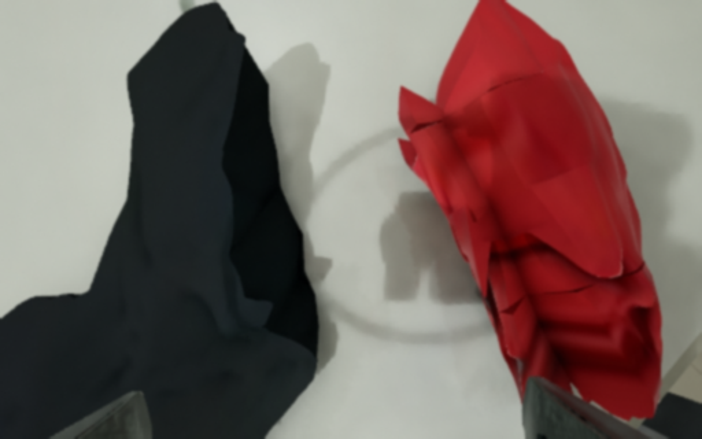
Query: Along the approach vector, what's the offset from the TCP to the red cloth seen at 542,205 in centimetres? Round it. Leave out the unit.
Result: 11
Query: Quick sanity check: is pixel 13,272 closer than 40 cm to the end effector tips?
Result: yes
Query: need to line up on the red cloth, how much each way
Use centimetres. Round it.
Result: right by 11; up by 2
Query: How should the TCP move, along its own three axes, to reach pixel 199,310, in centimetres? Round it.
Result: left by 8; down by 5; forward by 12
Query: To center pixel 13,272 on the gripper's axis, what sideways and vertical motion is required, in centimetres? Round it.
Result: left by 24; down by 5
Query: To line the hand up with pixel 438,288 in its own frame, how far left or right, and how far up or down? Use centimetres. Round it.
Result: right by 7; down by 6
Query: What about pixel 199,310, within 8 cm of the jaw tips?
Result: no
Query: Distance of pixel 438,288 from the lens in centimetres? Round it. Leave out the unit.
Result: 28
